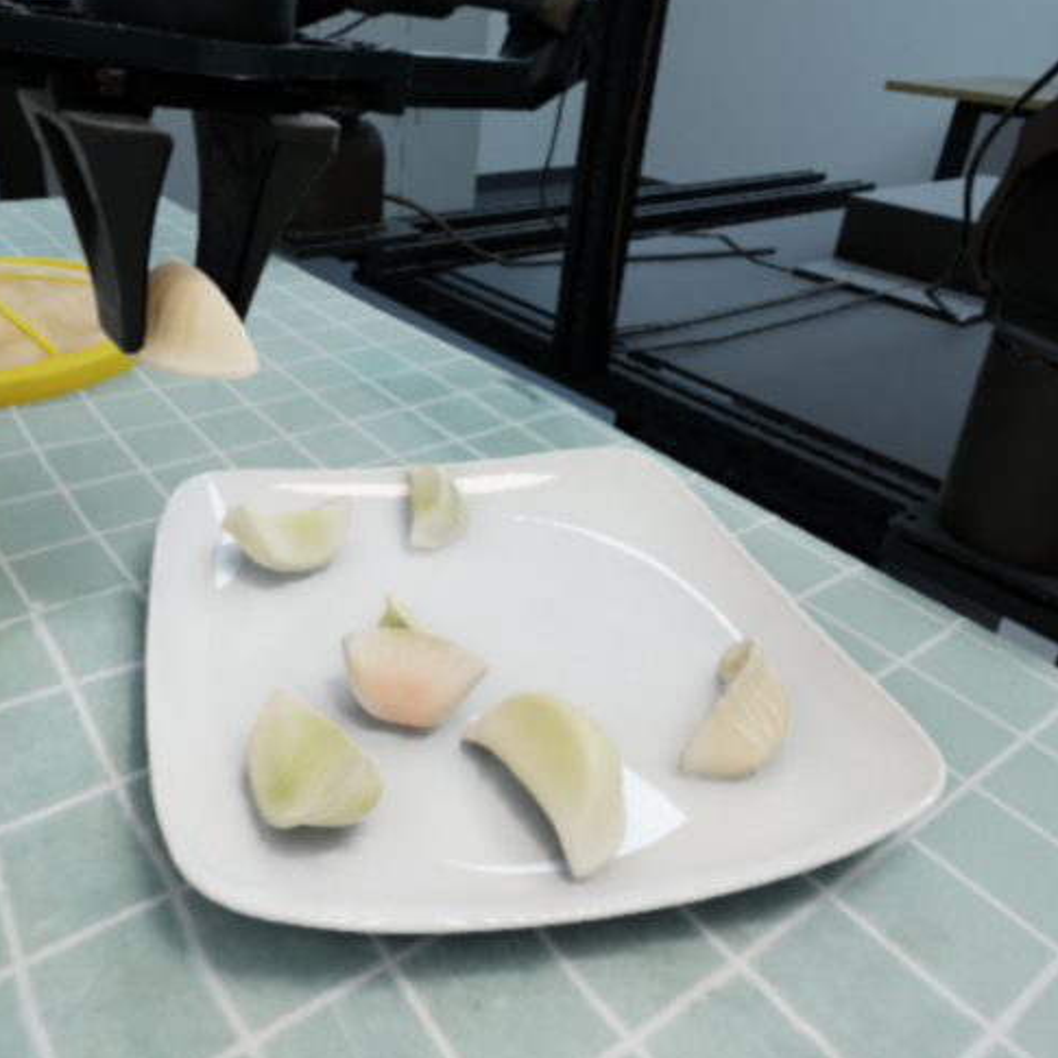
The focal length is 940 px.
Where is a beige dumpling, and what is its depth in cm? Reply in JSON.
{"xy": [184, 341], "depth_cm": 27.9}
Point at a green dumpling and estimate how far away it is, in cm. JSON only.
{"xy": [583, 810], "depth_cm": 25.4}
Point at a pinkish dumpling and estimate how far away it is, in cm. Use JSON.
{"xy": [415, 690], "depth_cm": 29.4}
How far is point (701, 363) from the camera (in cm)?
67.8
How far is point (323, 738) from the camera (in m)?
0.267
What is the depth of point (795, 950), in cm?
24.8
